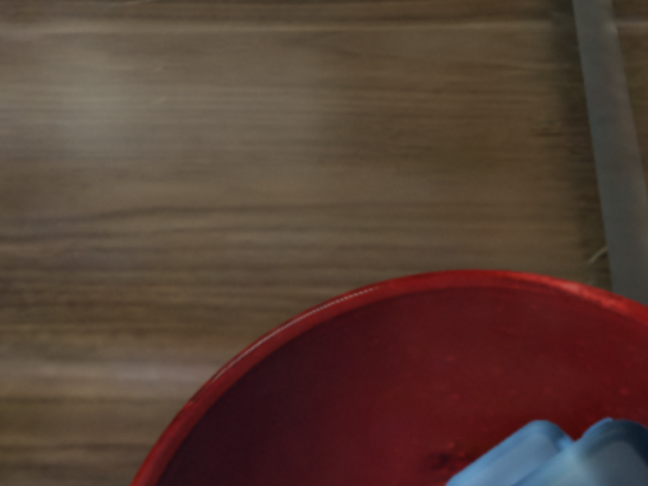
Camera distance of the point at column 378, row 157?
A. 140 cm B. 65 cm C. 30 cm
C
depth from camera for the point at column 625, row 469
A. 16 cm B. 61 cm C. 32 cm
A
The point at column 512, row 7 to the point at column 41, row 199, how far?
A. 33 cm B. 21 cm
B
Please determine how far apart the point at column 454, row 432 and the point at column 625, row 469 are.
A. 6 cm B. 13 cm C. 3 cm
A
